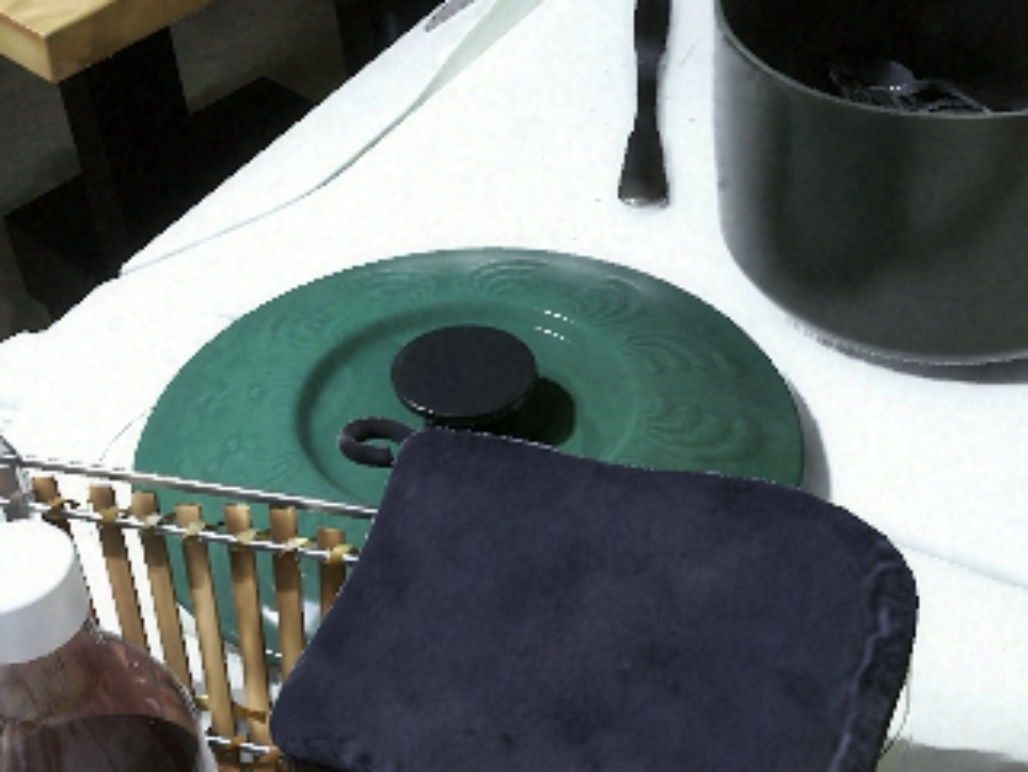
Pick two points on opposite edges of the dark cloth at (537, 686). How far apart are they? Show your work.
Actual size ≈ 15.7 cm
Opposite edges: (314, 631), (875, 771)
Apparent size = √((875 - 314)² + (771 - 631)²) = 578 px
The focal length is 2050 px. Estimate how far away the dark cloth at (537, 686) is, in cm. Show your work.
Depth = focal length × actual size / apparent size = 2050 × 15.7 / 578 = 55.7 cm
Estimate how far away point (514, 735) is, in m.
0.522
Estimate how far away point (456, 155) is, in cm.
92.0
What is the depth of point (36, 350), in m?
0.908
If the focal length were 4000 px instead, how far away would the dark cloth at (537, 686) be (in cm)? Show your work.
Depth = focal length × actual size / apparent size = 4000 × 15.7 / 578 = 108.7 cm
